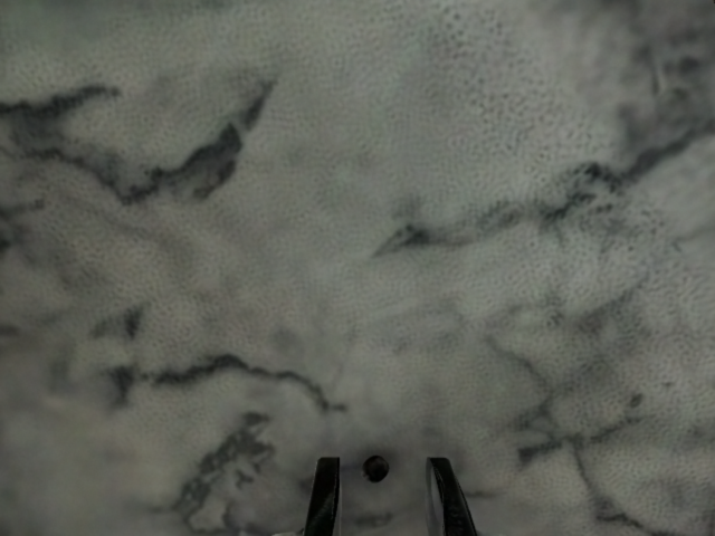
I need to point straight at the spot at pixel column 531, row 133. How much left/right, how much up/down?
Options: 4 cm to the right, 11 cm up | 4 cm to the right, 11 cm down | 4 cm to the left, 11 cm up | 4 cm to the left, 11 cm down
4 cm to the right, 11 cm up
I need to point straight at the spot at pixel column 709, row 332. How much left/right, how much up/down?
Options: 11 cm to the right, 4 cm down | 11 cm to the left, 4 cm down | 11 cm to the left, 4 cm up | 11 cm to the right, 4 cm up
11 cm to the right, 4 cm up
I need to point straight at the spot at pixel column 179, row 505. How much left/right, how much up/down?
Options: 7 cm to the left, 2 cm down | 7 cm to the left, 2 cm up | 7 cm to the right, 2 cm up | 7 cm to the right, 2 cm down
7 cm to the left, 2 cm down
